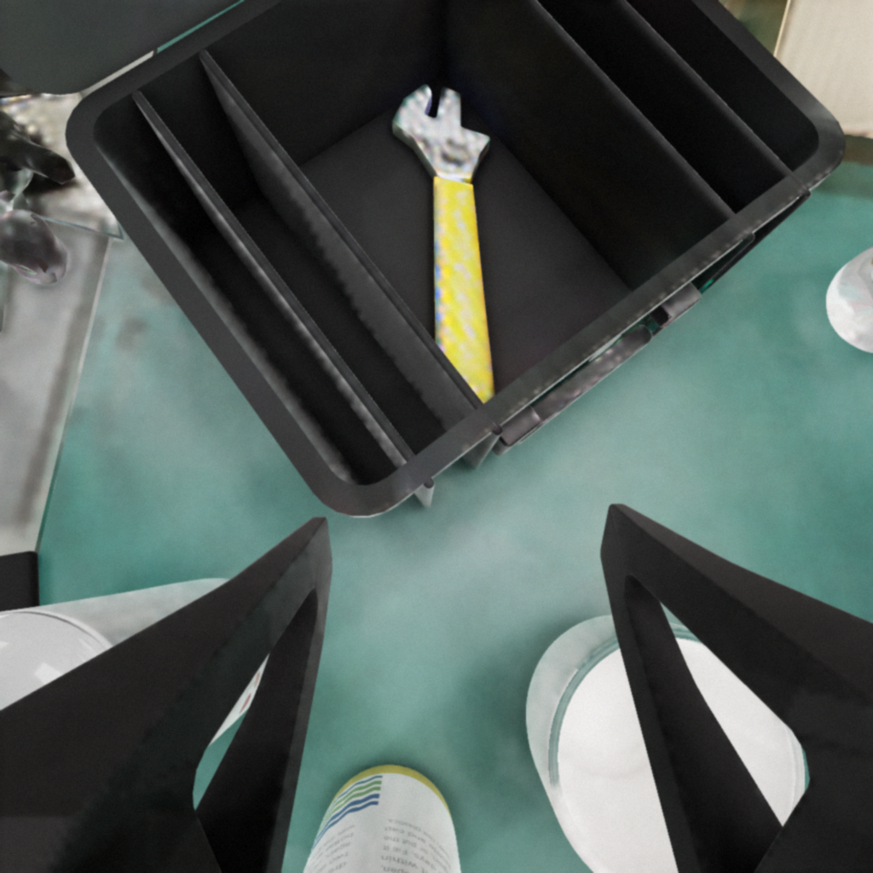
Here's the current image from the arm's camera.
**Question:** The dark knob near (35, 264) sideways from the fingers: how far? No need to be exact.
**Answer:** The left/right displacement of the dark knob near (35, 264) relative to the tool tip is 23 centimeters to the left.

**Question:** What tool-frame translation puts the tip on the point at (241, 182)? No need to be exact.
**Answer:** Getting the fingertips onto the point at (241, 182) requires moving 11 centimeters to the left, 5 centimeters up and 24 centimeters forward.

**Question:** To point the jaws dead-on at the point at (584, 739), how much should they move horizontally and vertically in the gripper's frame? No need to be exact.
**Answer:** Aiming the tool tip at the point at (584, 739) without moving forward requires 7 centimeters to the right and 19 centimeters down.

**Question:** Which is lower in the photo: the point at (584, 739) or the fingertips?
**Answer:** The point at (584, 739) is lower in the photo.

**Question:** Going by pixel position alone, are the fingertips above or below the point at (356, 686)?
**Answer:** In the picture, the fingertips are above the point at (356, 686).

